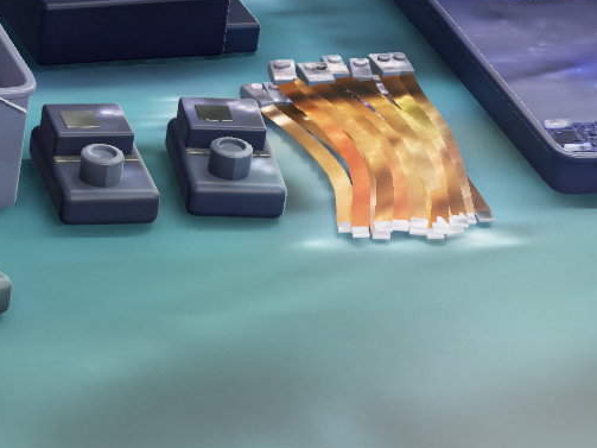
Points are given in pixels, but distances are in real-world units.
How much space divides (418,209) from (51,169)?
0.24m

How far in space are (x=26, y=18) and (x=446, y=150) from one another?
31.0cm

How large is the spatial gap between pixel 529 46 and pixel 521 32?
0.02 meters

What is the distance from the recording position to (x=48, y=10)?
2582 millimetres

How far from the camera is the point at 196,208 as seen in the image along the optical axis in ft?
8.00

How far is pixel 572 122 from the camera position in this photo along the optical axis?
8.610ft

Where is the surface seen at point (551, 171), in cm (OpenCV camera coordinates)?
(17.0, -3.5, 254.5)

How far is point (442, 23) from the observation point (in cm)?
268.5

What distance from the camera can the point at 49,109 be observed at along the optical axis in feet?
8.06

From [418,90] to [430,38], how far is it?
110 mm

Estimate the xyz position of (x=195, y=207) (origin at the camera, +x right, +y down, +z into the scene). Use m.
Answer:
(-0.067, -0.011, 2.438)

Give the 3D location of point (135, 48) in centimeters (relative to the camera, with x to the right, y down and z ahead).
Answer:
(-11.3, -12.2, 262.5)

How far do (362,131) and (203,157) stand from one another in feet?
0.44

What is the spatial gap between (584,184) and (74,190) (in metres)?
0.36

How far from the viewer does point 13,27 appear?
8.660 ft

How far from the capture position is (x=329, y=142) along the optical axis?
100.31 inches

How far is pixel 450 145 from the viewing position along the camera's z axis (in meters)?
2.55

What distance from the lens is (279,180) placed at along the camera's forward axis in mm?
2453
